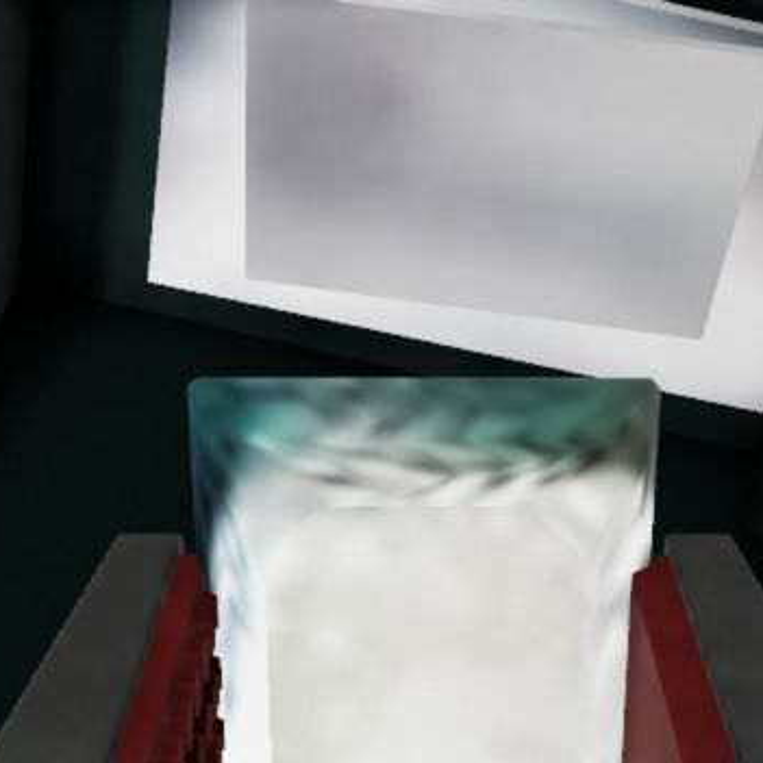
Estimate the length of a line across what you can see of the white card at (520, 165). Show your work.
Actual span ≈ 5.8 cm
Edge pixels: (245, 130), (743, 195)
Apparent span = sqrt((743 - 245)^2 + (195 - 130)^2) = 502 px
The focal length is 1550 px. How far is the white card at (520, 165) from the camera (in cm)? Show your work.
Depth = focal length * actual span / apparent span = 1550 * 5.8 / 502 = 17.9 cm
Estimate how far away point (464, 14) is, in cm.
16.5
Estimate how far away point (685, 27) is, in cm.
16.5
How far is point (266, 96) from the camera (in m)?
0.175
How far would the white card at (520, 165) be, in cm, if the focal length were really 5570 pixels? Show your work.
Depth = focal length * actual span / apparent span = 5570 * 5.8 / 502 = 64.4 cm
